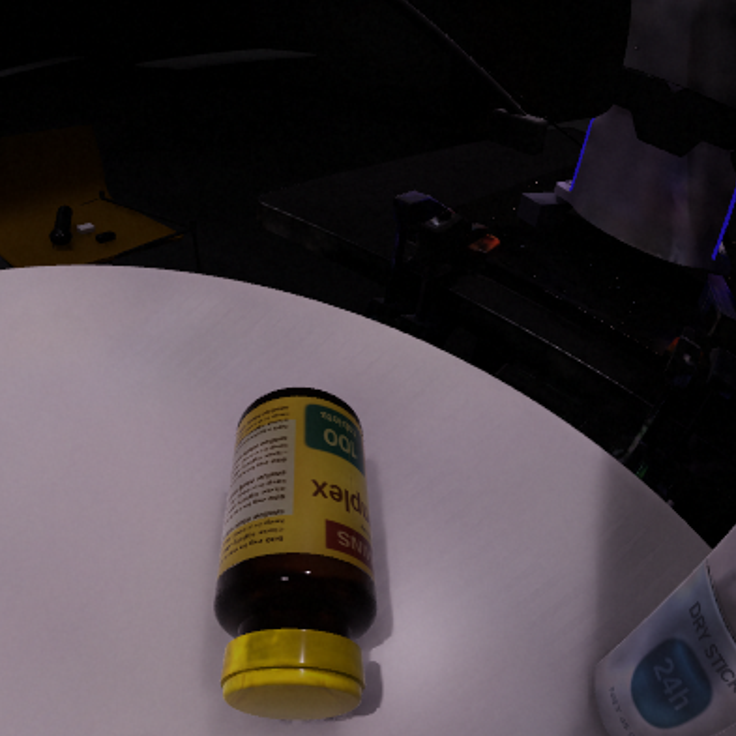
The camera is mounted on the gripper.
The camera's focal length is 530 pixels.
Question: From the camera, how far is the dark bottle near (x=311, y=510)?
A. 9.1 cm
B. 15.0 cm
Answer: B.

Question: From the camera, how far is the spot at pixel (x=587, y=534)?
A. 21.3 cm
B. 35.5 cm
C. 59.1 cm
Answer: A.

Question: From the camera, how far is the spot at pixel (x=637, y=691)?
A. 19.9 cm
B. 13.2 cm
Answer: B.

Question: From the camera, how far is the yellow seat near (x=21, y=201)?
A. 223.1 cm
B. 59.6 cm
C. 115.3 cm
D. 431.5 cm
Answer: C.

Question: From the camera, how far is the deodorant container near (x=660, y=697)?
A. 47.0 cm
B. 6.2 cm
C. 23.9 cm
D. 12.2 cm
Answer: D.

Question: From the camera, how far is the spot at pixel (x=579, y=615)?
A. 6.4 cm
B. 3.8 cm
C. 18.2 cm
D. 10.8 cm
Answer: C.

